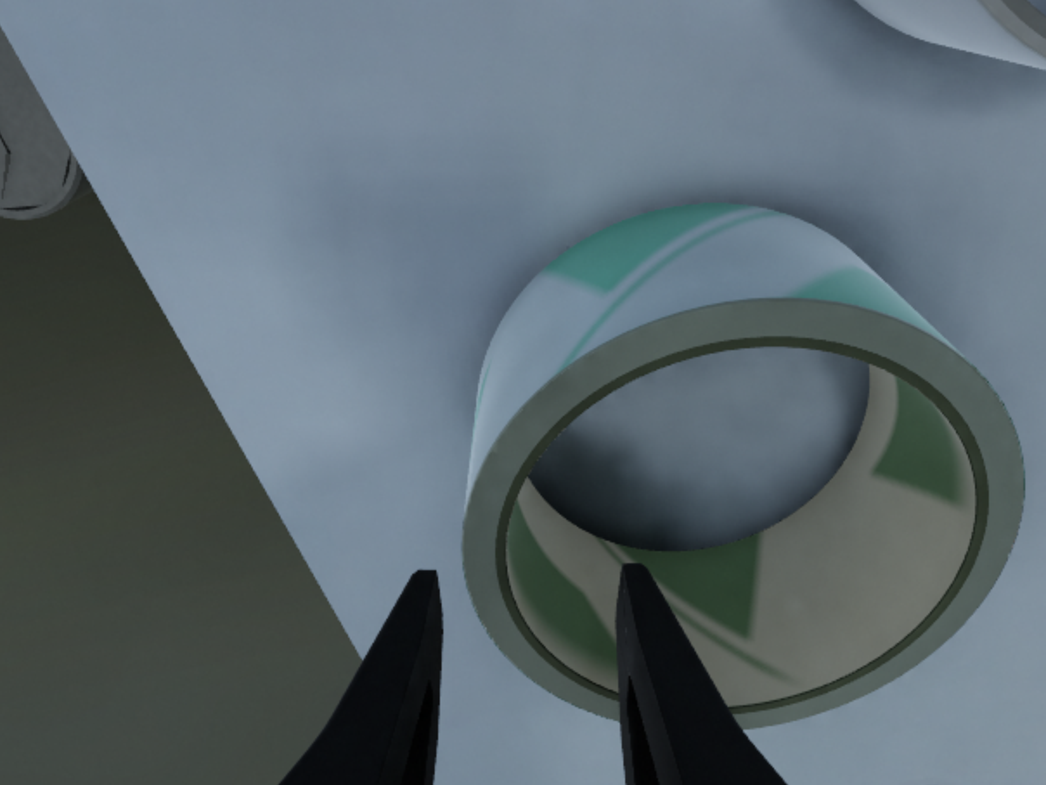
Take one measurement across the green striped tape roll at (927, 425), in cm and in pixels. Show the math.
Real span: about 8.7 cm
Edges: (471, 447), (1024, 489)
Span in pixels = sqrt((1024 - 471)^2 + (489 - 447)^2) = 555 px
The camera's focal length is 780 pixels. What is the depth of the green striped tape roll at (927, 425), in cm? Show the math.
Distance from the camera = focal length * real span / span in pixels = 780 * 8.7 / 555 = 12.2 cm
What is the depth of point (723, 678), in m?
0.15
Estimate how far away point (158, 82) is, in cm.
13.4
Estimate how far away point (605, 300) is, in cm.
12.0
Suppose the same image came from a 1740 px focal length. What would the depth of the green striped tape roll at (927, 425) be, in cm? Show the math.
Distance from the camera = focal length * real span / span in pixels = 1740 * 8.7 / 555 = 27.3 cm
